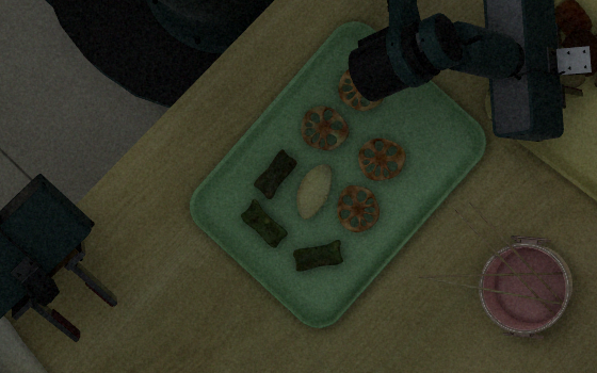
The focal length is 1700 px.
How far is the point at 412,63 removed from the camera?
155.8cm

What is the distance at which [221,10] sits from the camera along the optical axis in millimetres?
2316

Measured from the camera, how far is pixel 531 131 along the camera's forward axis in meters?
1.66

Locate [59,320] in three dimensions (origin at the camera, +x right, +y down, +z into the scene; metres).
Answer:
(-0.256, 0.144, 1.842)

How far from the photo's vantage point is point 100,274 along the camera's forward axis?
2.00 m

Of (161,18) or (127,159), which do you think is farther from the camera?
(161,18)

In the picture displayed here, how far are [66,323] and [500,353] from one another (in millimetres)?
480

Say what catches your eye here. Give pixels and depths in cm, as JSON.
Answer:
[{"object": "green tray", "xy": [434, 167], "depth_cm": 191.5}, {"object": "pale oval food slice", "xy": [320, 191], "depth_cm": 193.2}]

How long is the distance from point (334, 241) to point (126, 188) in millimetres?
257

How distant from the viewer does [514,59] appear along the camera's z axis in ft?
5.38

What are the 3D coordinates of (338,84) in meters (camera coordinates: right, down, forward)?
(0.046, -0.116, 1.941)

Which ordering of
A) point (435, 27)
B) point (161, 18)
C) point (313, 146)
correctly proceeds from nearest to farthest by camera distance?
1. point (435, 27)
2. point (313, 146)
3. point (161, 18)

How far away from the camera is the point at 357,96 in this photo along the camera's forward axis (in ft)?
6.33

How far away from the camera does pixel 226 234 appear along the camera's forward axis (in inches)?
77.36

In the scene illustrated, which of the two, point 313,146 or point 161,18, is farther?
point 161,18

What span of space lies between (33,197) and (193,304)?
0.28 m

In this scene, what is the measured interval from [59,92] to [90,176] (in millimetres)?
148

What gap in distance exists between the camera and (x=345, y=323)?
193.7 centimetres
